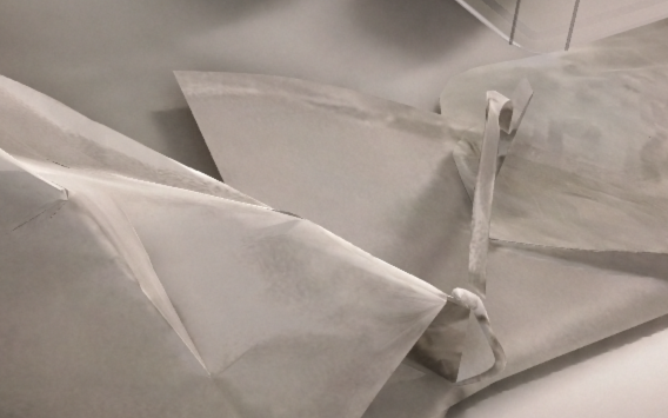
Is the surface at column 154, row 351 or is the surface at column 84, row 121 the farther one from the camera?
the surface at column 84, row 121
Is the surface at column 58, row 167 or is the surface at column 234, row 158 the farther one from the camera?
the surface at column 234, row 158
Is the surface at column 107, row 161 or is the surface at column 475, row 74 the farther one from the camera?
the surface at column 475, row 74
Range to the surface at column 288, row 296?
around 35.4 centimetres
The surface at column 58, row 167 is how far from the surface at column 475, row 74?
around 16.8 centimetres
